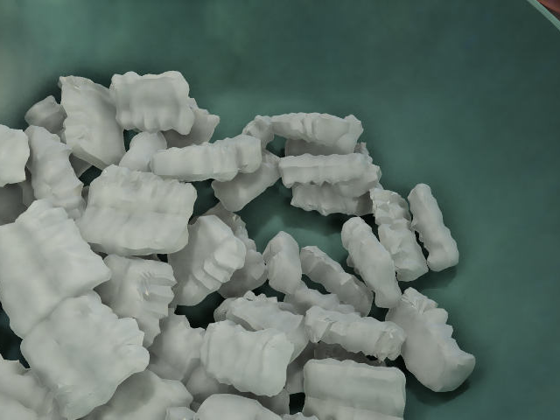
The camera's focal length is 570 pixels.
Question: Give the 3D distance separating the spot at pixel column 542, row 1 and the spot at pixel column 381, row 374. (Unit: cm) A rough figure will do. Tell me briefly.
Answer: The distance is about 18 centimetres.

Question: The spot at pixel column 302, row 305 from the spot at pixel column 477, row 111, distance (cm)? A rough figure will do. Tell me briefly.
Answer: About 7 centimetres, straight-line.

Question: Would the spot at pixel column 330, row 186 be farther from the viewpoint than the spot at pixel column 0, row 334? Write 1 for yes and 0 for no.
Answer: 1

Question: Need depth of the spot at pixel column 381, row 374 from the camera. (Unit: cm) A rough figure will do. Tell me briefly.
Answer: Estimated at 13 centimetres.

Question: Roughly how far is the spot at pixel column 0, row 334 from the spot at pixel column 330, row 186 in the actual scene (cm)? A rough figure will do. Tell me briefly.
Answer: Close to 10 centimetres.

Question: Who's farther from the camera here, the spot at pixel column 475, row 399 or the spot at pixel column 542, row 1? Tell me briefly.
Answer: That's the spot at pixel column 542, row 1.

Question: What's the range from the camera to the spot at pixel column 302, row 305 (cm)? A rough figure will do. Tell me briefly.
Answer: Roughly 16 centimetres.

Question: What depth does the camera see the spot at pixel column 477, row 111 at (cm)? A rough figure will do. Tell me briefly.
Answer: Depth: 16 centimetres.

